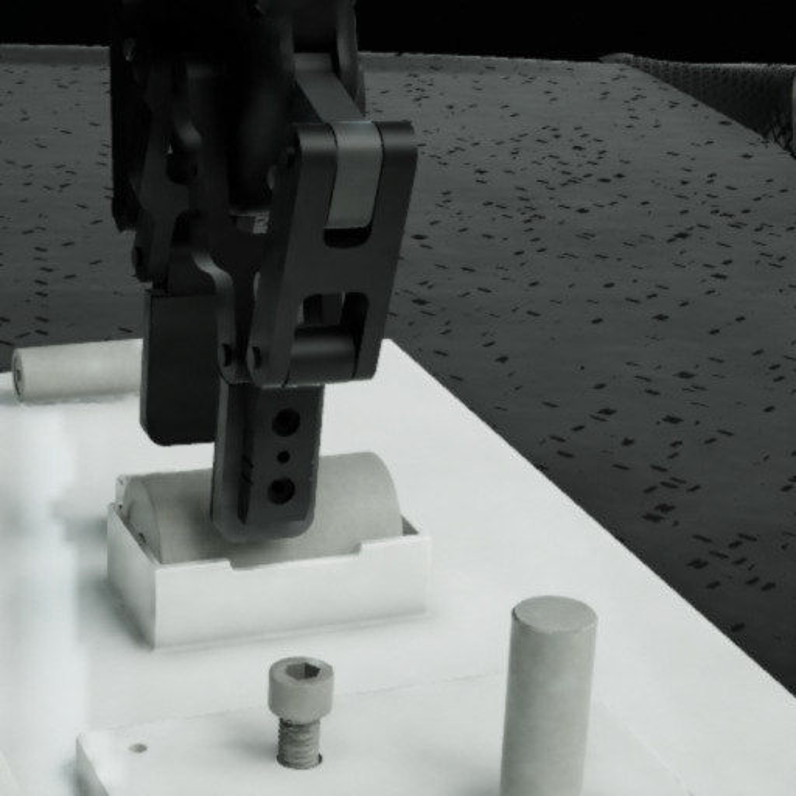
The small grey screw located at (297,680), length end to end?
2.2 cm

Ignore everything else; how wide is the small grey screw located at (297,680)?
1.1 cm

Distance from the small grey screw located at (297,680) to the grey cylinder peg located at (562,678)?
5.9 cm

